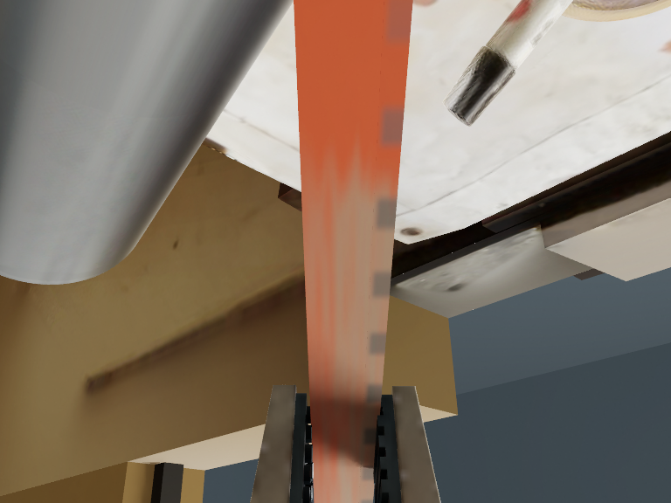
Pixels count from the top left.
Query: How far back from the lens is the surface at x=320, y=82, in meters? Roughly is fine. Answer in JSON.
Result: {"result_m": 0.07}
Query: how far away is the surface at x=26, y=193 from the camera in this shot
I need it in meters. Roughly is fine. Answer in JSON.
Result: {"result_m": 0.24}
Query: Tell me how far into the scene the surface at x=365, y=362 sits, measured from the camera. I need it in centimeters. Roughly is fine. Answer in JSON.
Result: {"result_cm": 10}
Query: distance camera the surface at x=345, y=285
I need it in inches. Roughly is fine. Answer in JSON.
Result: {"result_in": 4}
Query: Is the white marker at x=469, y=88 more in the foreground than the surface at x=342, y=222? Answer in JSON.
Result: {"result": false}
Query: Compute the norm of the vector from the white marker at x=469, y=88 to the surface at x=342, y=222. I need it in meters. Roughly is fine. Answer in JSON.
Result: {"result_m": 0.16}
